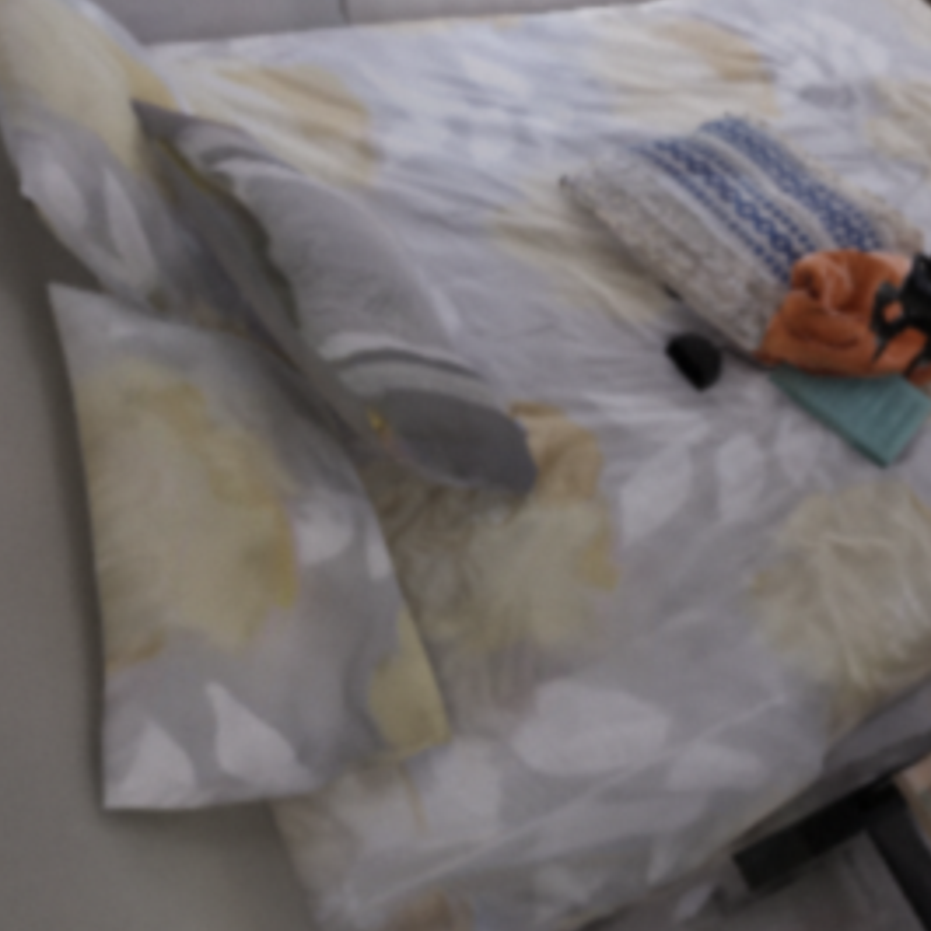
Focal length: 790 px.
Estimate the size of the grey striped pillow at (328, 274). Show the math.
Actual span ≈ 61.2 cm
Edge pixels: (211, 119), (492, 492)
Span in the image = √((492 - 211)² + (492 - 119)²) = 467 px
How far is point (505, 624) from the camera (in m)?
0.987
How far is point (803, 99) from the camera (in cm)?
172.3
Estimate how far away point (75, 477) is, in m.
0.801
